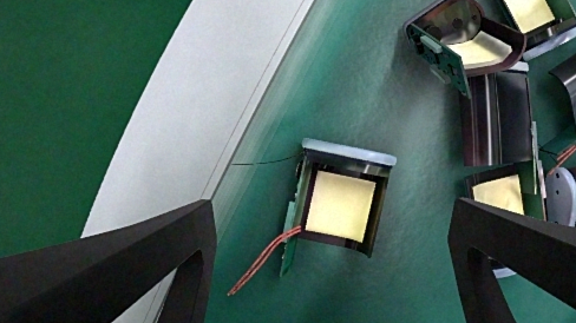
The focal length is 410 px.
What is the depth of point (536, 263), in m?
0.061
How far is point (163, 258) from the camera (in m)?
0.068
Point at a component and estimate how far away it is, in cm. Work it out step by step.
Location: (345, 205)
Opposite edges: (286, 214), (371, 255)
Size in pixels = √((371 - 286)² + (255 - 214)²) = 94 px
Physical size ≈ 3.6 cm
Depth = focal length × physical size / size in pixels = 410 × 3.6 / 94 = 15.7 cm
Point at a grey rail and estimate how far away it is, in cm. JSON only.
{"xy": [155, 158], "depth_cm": 16.5}
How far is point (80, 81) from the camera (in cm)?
18.4
